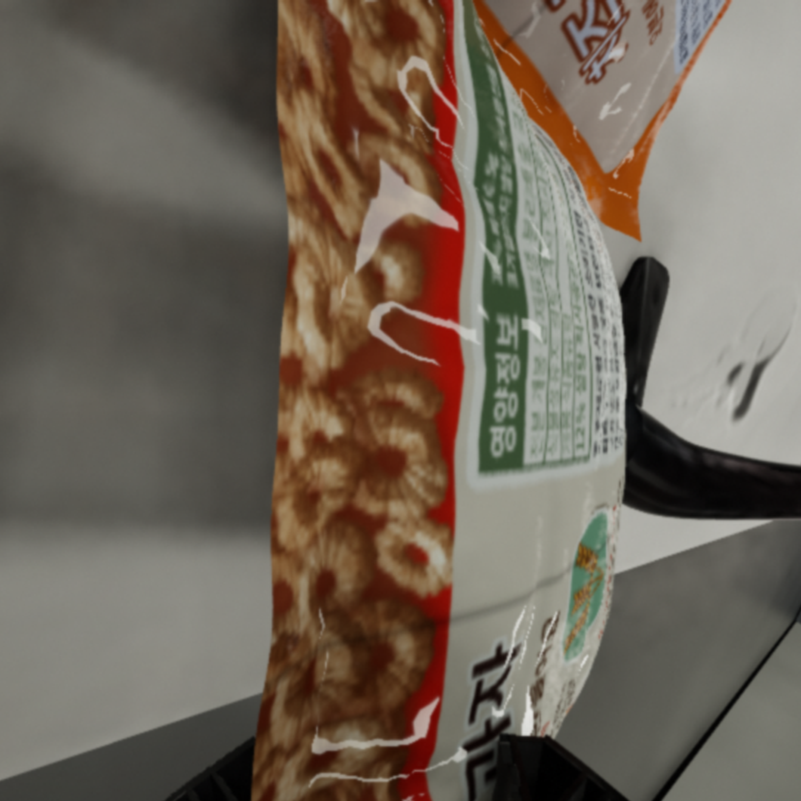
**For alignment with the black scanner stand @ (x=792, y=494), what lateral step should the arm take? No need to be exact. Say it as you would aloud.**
Right by seventeen centimetres

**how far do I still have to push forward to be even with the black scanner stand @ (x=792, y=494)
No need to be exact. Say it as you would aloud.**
Eighteen centimetres

